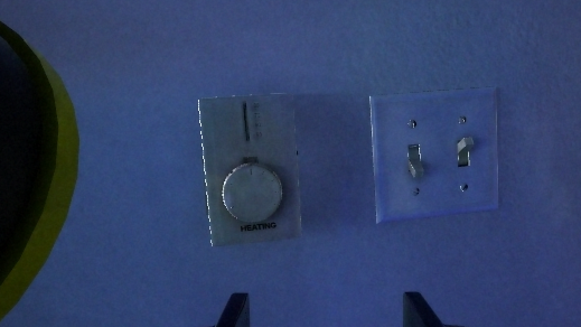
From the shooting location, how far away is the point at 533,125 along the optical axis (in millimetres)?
364

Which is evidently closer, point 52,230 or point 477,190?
point 52,230

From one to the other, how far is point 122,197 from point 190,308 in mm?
112

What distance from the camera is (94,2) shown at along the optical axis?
0.323 m

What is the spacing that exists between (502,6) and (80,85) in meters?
0.360

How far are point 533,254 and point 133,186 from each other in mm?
367

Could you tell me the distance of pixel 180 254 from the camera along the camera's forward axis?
1.166 feet

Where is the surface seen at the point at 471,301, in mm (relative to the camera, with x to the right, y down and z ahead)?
(171, 130, 384)

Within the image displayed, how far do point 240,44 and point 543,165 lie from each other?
29.5 cm

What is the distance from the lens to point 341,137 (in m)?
0.352

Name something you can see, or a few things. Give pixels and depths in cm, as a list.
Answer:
- light switch toggle (415, 160): 35.4 cm
- thermostat dial (256, 198): 30.5 cm

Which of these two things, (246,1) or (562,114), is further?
(562,114)

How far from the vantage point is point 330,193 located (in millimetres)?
358

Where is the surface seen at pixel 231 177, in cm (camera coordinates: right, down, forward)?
(-4.3, 1.0, 30.1)

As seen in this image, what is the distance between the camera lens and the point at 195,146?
344 mm

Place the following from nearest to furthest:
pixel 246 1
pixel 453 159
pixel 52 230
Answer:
pixel 52 230 < pixel 246 1 < pixel 453 159

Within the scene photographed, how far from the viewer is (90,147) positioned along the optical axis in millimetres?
338

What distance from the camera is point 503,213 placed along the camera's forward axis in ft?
1.226
